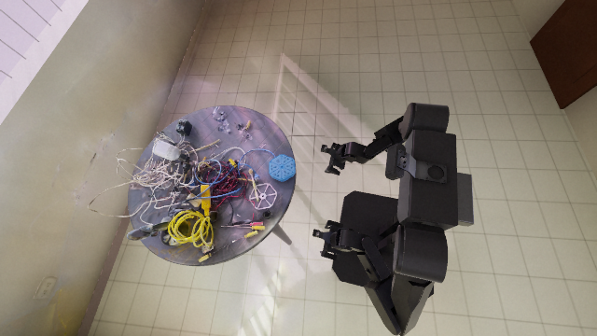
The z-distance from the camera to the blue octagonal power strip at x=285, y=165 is 1.3m.
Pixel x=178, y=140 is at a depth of 1.5m.
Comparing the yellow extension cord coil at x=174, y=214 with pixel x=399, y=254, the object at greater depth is the yellow extension cord coil at x=174, y=214.
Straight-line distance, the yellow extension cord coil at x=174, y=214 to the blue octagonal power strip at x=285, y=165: 0.6m.
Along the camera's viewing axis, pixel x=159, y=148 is 1.3m out.
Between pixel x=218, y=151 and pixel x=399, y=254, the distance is 1.1m.
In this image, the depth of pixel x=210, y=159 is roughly 1.4m.
